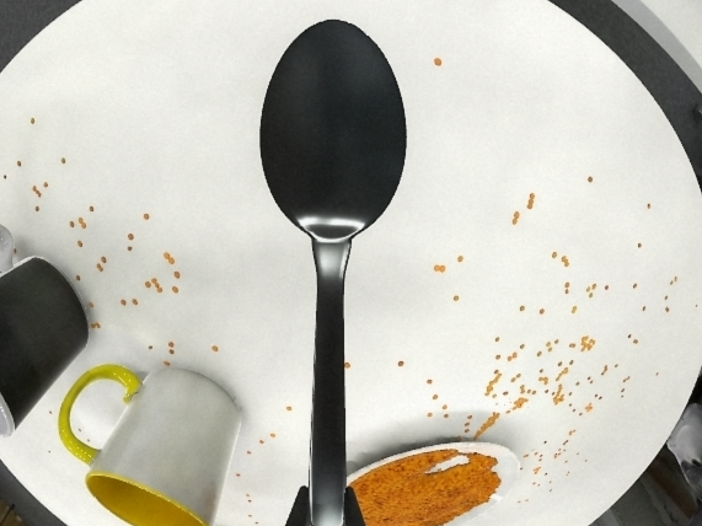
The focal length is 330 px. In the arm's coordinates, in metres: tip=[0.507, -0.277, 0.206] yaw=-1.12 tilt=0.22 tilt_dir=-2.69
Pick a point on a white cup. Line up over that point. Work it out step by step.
White cup: pixel (155, 471)
Where the gripper would land: (330, 324)
Gap right in the picture: about -0.091 m
Gap up in the picture: about -0.043 m
Picture right, in the arm's axes = (cos(yaw), sin(yaw)) = (cos(-1.12), sin(-1.12)) = (0.436, -0.900)
Picture up, in the arm's axes = (-sin(yaw), cos(yaw)) = (0.900, 0.436)
Move = gap right * picture right + gap up * picture up = -0.091 * (0.436, -0.900) + (-0.043) * (0.900, 0.436) = (-0.078, 0.063) m
Target = tip + move = (0.507, -0.277) + (-0.078, 0.063) = (0.429, -0.214) m
Distance to move = sqrt((-0.078)^2 + 0.063^2) = 0.100 m
Already lined up (within 0.02 m)? 0.100 >= 0.02, so no
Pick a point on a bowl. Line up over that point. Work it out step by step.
Bowl: pixel (505, 466)
Where the gripper would land: (330, 324)
Gap right in the picture: about 0.160 m
Gap up in the picture: about -0.155 m
Picture right, in the arm's axes = (cos(yaw), sin(yaw)) = (cos(-1.12), sin(-1.12)) = (0.436, -0.900)
Picture up, in the arm's axes = (-sin(yaw), cos(yaw)) = (0.900, 0.436)
Move = gap right * picture right + gap up * picture up = 0.160 * (0.436, -0.900) + (-0.155) * (0.900, 0.436) = (-0.070, -0.212) m
Target = tip + move = (0.507, -0.277) + (-0.070, -0.212) = (0.437, -0.489) m
Distance to move = sqrt((-0.070)^2 + (-0.212)^2) = 0.223 m
Already lined up (within 0.02 m)? 0.223 >= 0.02, so no
